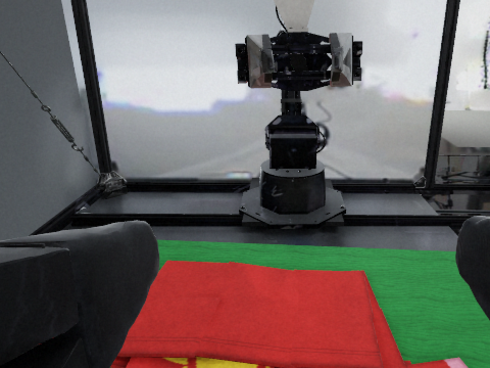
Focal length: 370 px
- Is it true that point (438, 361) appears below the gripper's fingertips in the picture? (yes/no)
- Yes.
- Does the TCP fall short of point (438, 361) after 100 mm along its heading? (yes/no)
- Yes
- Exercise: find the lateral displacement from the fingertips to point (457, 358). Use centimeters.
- Maybe 13.6 cm to the right.
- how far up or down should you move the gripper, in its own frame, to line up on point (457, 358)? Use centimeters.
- It's 22.0 cm down.
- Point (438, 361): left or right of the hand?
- Right!
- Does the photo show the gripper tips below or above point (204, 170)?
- In the photo, the gripper tips are below point (204, 170).
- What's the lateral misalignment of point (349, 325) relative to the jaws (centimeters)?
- It's 4.6 cm to the right.
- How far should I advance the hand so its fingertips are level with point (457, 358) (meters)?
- Something like 0.183 m.
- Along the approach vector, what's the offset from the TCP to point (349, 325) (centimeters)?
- Roughly 21.6 cm.
